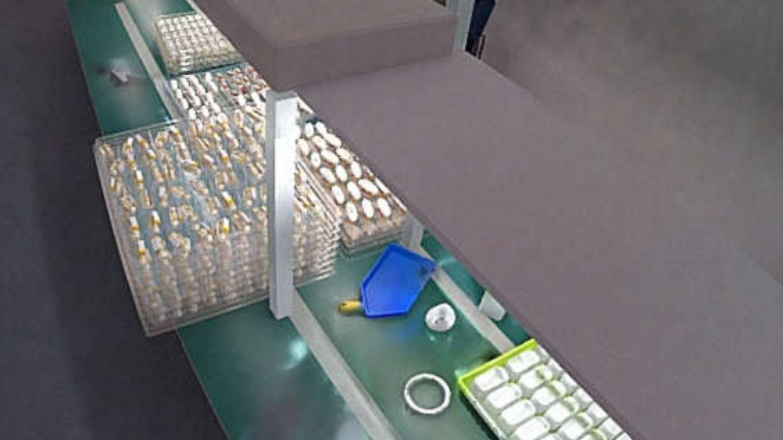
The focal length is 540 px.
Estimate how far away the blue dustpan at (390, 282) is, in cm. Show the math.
Real size ≈ 12.8 cm
Opposite edges: (370, 269), (415, 299)
Apparent size = √((415 - 370)² + (299 - 269)²) = 54 px
Distance = focal length × real size / apparent size = 540 × 12.8 / 54 = 128.0 cm
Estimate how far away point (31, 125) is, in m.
2.768
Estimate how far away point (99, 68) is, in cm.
190.0
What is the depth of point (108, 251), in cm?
211.8
